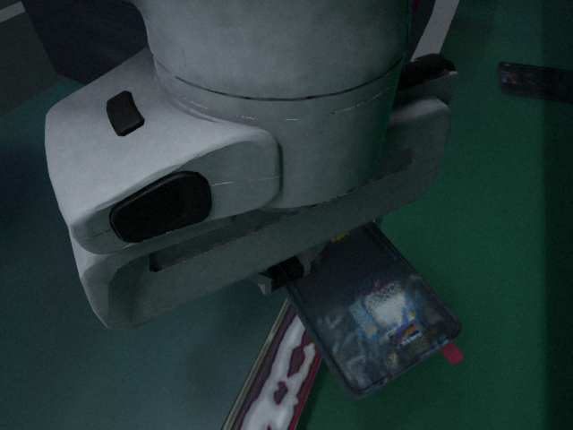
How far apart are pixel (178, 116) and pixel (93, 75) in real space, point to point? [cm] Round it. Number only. 48
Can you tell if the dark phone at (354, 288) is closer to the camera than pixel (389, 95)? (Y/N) N
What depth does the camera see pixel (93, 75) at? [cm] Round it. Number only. 51
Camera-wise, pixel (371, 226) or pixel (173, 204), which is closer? pixel (173, 204)
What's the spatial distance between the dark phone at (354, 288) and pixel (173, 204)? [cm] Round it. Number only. 16
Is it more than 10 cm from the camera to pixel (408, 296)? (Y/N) Y
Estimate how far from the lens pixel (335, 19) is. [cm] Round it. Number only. 9
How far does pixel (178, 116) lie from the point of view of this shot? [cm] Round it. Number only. 12
